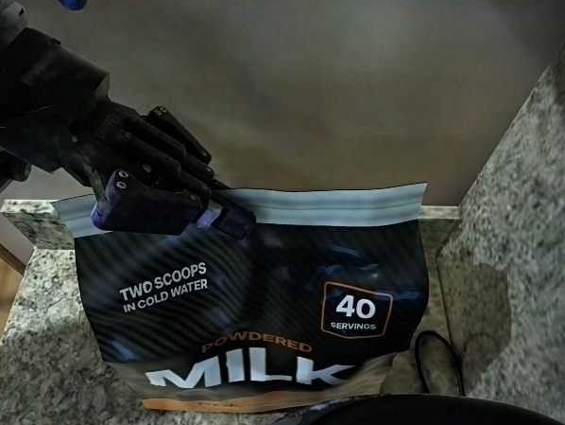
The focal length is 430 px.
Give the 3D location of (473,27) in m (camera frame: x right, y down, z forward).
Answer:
(0.151, -0.145, 0.345)

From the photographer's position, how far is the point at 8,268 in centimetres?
164.0

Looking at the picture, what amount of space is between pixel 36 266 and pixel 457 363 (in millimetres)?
599

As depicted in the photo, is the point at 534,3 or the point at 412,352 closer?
the point at 534,3

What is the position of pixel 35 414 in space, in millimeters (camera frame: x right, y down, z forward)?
(-303, 247, 527)

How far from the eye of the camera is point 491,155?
47.1 centimetres

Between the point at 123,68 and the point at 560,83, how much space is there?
14.51 inches

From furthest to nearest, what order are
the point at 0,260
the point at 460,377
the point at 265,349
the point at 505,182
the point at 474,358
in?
the point at 0,260, the point at 460,377, the point at 474,358, the point at 505,182, the point at 265,349

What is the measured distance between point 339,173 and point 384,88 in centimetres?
13.1

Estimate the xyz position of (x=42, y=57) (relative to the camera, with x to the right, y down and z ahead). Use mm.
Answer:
(-131, -84, 236)

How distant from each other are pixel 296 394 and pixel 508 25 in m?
0.395

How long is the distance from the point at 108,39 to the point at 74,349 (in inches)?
16.02

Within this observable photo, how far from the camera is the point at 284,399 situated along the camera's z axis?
1.575 ft

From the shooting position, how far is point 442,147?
0.465m

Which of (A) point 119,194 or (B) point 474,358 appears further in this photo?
(B) point 474,358

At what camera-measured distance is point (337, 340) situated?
37.1 centimetres

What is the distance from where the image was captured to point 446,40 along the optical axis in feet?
1.163

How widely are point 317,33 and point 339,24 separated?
0.019 metres

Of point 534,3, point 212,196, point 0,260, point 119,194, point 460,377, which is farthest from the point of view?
point 0,260

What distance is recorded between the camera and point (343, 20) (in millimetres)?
341

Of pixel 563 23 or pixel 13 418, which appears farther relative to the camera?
pixel 13 418

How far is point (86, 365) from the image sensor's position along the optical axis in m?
0.557

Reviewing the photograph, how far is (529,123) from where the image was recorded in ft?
1.307
